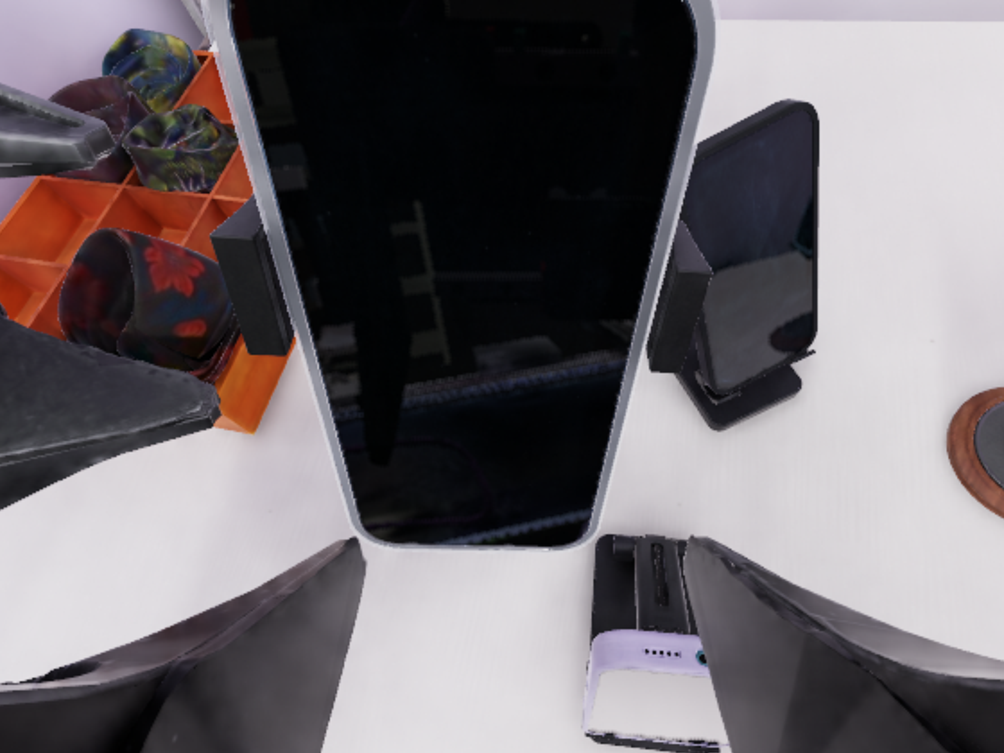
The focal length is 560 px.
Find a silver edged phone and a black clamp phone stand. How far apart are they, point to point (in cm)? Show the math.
Silver edged phone: pixel (407, 147), depth ~ 9.3 cm
Black clamp phone stand: pixel (253, 248), depth ~ 9.9 cm
Gap in the image plane ~ 3.3 cm
Depth gap = 9.9 - 9.3 = 0.6 cm
Straight-line distance = sqrt(gap in the image plane**2 + depth gap**2) = sqrt(3.3**2 + 0.6**2) = 3.4 cm
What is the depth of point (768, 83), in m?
0.51
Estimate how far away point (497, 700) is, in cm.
32.3
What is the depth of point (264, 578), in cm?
36.5
